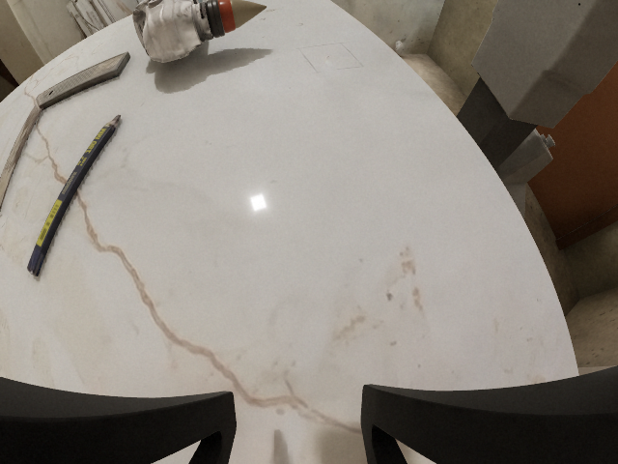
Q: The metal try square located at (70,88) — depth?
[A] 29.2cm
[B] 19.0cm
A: [B]
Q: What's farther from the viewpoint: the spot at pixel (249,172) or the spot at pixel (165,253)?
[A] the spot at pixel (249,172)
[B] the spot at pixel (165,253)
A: [A]
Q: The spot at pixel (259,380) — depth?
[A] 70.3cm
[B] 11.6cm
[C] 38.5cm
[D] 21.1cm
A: [B]
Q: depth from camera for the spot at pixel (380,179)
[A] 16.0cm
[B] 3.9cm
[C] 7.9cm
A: [A]
